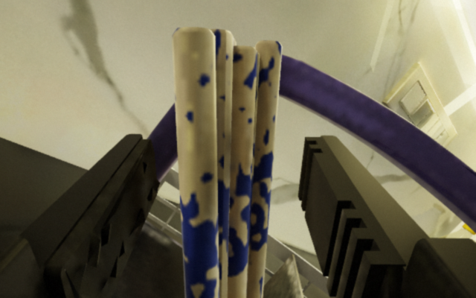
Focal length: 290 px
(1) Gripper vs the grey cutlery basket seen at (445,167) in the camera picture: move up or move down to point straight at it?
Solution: Down.
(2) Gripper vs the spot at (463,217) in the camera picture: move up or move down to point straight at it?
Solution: Down.
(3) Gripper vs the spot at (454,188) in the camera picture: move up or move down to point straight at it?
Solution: Down.
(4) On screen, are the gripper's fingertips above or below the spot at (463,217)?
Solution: Above.
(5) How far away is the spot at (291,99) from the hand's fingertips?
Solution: 4.5 cm.
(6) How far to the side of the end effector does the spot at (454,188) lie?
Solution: Right by 7.7 cm.
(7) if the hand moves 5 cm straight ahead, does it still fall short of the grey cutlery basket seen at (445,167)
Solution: No.
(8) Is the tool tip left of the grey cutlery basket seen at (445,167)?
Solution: Yes.
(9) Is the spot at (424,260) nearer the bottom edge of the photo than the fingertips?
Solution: Yes.
